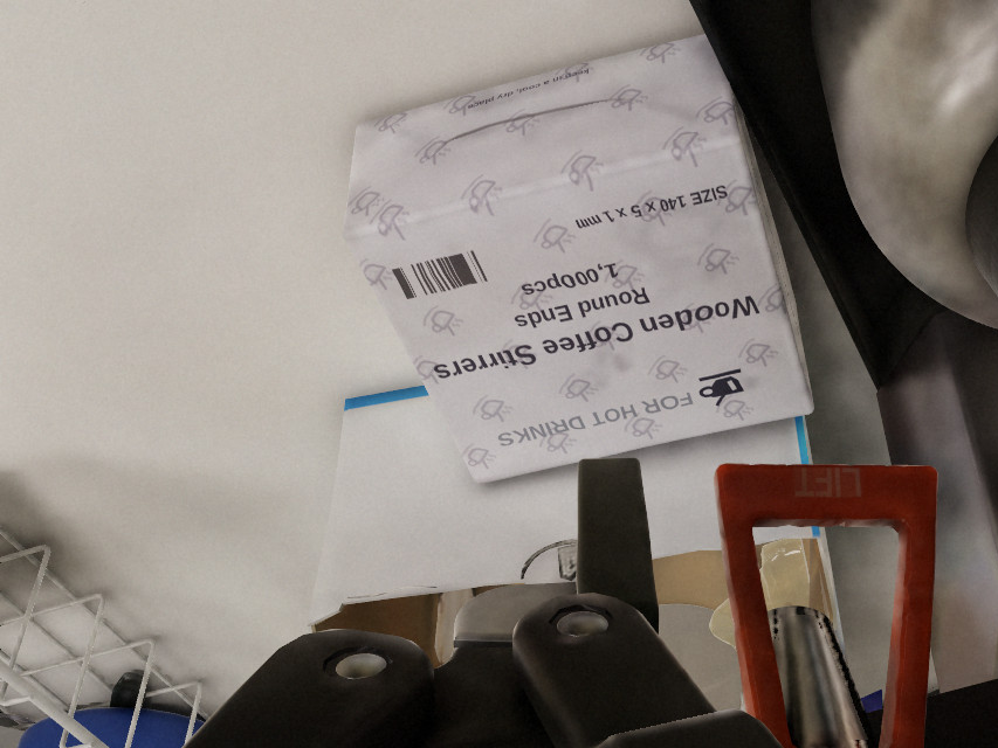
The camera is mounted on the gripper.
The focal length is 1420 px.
The white printed box at (538,310) and the white dish rack at (130,684) sit about 42.0 centimeters from each other.
The camera's distance to the white dish rack comes out to 80.2 centimeters.
In reality, the white printed box at (538,310) is 14.6 centimeters wide.
Relative to the camera, the white printed box at (538,310) sits at a depth of 52.5 centimeters.
